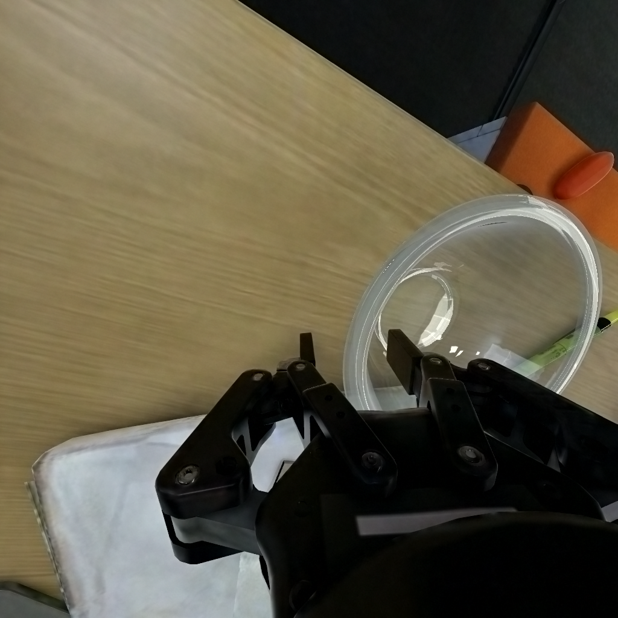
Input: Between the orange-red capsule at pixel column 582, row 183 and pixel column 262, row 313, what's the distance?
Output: 19 inches.
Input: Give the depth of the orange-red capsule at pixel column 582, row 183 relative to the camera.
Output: 15 inches.
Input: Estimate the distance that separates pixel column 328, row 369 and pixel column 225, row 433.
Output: 6 inches.
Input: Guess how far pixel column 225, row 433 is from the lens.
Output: 3 inches.
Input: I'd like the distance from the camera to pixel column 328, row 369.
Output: 9 inches.
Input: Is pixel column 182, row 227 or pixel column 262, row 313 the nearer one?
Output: Pixel column 182, row 227.
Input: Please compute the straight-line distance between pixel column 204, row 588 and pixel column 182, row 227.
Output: 11 inches.
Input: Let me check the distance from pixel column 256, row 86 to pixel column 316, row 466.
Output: 8 inches.
